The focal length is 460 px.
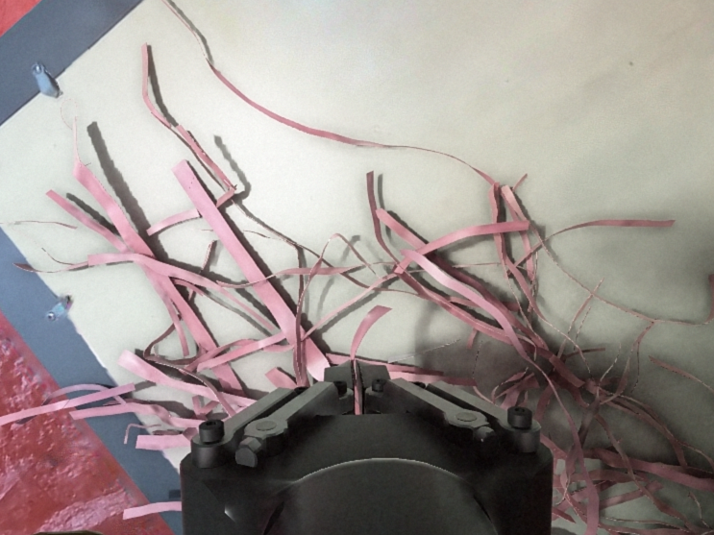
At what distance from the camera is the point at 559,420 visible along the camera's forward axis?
0.985 feet

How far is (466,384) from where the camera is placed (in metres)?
0.277

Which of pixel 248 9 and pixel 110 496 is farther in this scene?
pixel 110 496

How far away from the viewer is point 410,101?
0.914 ft

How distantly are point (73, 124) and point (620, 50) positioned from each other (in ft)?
1.085

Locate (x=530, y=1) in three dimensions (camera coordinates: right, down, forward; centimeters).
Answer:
(10.0, -15.2, 26.4)

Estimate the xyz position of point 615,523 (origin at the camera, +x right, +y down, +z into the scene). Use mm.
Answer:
(174, 173, 308)

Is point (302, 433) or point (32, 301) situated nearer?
point (302, 433)

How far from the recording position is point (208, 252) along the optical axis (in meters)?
0.306

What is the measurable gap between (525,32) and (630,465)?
0.892 feet

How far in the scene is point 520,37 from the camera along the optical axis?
26.7 cm

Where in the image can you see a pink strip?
(504, 323)

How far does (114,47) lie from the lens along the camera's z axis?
29.1 cm

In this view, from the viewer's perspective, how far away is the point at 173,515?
0.340 m

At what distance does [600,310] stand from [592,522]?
0.407 feet

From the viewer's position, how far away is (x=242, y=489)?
0.101 m

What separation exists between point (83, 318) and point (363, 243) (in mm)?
203

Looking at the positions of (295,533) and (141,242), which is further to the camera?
(141,242)
